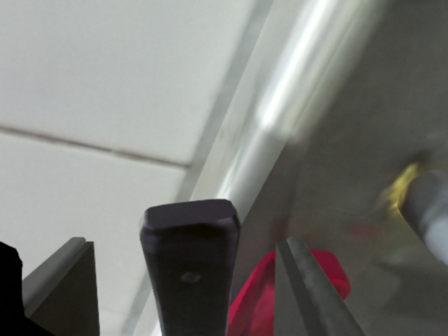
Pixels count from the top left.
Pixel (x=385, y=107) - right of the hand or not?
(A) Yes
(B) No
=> A
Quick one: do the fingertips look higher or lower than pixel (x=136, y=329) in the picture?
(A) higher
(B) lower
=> A
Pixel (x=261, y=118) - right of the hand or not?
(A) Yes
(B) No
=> A
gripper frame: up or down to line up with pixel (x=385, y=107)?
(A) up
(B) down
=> A
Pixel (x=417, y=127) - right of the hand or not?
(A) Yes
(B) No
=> A
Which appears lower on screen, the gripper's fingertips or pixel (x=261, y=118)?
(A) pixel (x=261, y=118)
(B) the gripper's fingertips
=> B
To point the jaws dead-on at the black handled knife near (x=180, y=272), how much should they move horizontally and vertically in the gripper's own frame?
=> 3 mm to the left / 0 mm up.
